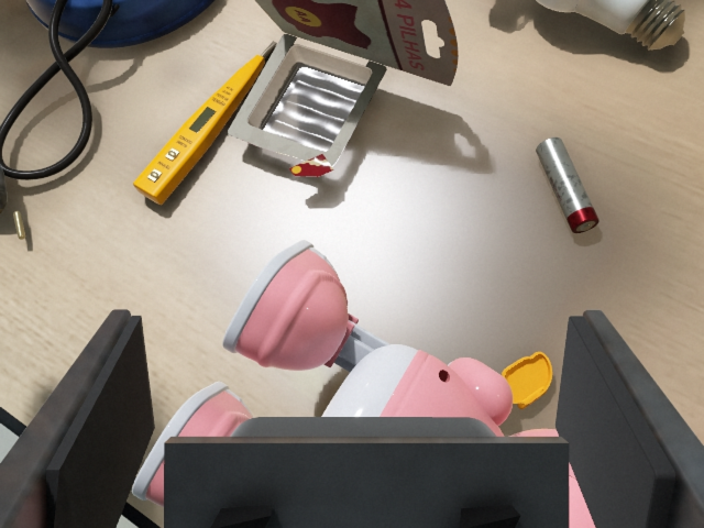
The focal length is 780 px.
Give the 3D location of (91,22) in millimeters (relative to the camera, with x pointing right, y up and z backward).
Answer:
(-155, 144, -467)

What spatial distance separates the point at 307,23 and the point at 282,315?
20.4 cm

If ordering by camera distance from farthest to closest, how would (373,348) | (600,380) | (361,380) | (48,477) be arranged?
(373,348) > (361,380) > (600,380) > (48,477)

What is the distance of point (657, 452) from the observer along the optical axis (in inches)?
4.77

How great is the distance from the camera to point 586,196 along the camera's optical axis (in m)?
0.38

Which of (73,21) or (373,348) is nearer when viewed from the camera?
(373,348)

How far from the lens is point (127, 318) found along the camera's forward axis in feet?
0.53

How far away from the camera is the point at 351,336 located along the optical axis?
0.969 ft

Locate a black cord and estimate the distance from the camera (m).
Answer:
[74, 80], 0.454 m

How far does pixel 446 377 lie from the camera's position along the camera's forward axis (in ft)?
0.95

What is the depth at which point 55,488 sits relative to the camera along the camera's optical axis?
0.386 feet

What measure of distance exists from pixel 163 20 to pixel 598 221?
0.28m

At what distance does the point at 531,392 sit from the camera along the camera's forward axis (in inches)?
14.11

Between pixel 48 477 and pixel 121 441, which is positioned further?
pixel 121 441

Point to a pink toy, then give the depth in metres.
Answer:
[275,333], 0.270 metres

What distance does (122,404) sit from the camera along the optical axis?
0.15 metres

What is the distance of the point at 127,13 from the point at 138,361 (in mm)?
356

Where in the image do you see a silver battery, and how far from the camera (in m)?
(580, 211), 0.379 m

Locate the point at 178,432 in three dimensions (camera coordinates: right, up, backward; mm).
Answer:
(-57, -56, -260)

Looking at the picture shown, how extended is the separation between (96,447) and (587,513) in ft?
0.61

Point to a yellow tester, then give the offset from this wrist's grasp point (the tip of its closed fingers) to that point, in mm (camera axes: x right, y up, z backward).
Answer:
(164, 166), offset (-104, 77, -261)
